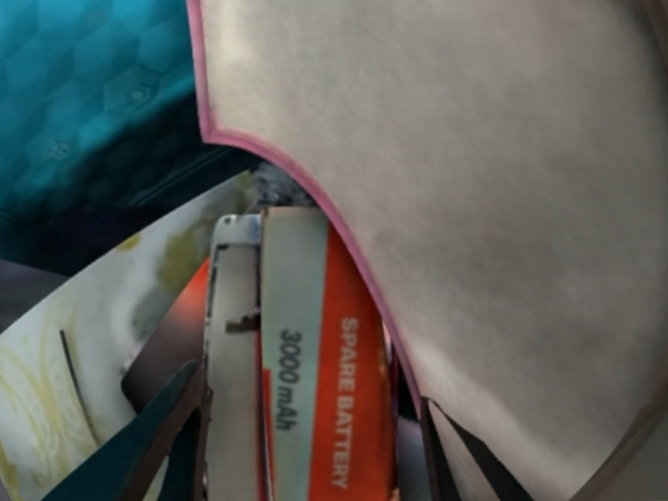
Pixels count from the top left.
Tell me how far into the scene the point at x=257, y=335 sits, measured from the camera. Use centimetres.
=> 11.5 cm
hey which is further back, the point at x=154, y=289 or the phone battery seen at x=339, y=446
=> the point at x=154, y=289
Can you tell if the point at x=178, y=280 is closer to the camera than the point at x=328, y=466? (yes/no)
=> no
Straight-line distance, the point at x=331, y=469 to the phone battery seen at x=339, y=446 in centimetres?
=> 1.0 cm
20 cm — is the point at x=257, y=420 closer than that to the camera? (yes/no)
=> yes
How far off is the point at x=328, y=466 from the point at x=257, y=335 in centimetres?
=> 5.6 cm
